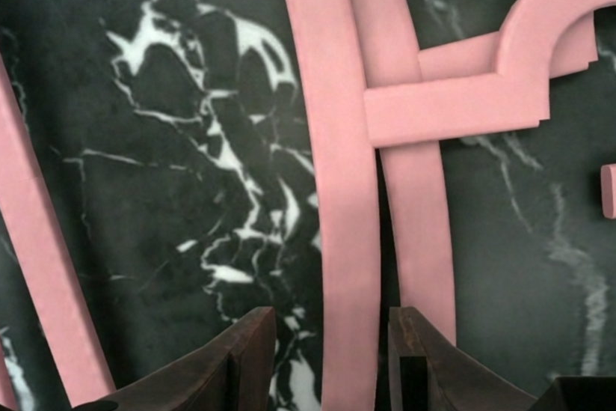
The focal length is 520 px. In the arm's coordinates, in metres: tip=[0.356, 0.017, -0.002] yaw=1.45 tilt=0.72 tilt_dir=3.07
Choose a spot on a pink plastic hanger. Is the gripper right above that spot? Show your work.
Pink plastic hanger: at (30, 232)
Spot straight below the gripper: (336, 295)
Gap right in the picture ~ -0.082 m
Gap up in the picture ~ 0.017 m
Picture right, in the arm's axes = (cos(yaw), sin(yaw)) = (cos(1.45), sin(1.45)) = (0.121, 0.993)
Picture up, in the arm's axes = (-sin(yaw), cos(yaw)) = (-0.993, 0.121)
Move = gap right * picture right + gap up * picture up = -0.082 * (0.121, 0.993) + 0.017 * (-0.993, 0.121) = (-0.027, -0.079) m
Target = tip + move = (0.356, 0.017) + (-0.027, -0.079) = (0.329, -0.062) m
Distance to move = sqrt((-0.027)**2 + (-0.079)**2) = 0.083 m
Lined up (within 0.02 m)? 0.083 >= 0.02, so no
